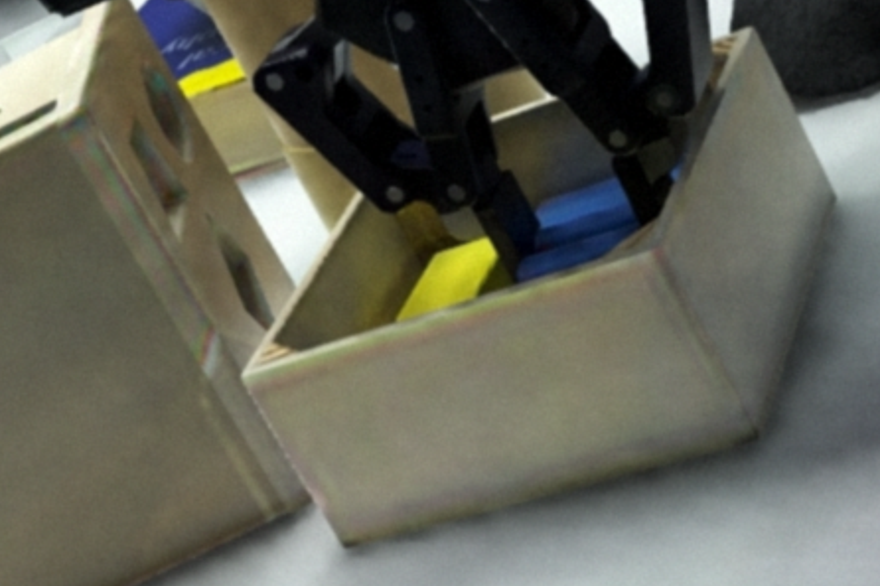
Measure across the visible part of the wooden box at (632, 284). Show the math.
Real span ≈ 18.3 cm
Opposite edges: (276, 437), (836, 197)
Apparent span = sqrt((836 - 276)^2 + (437 - 197)^2) = 609 px
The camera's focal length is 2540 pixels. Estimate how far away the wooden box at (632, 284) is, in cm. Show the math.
Depth = focal length * real span / apparent span = 2540 * 18.3 / 609 = 76.3 cm
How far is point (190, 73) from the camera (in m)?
1.089
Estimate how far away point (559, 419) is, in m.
0.677
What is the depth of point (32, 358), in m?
0.746
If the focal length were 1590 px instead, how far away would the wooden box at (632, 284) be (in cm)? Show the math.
Depth = focal length * real span / apparent span = 1590 * 18.3 / 609 = 47.8 cm
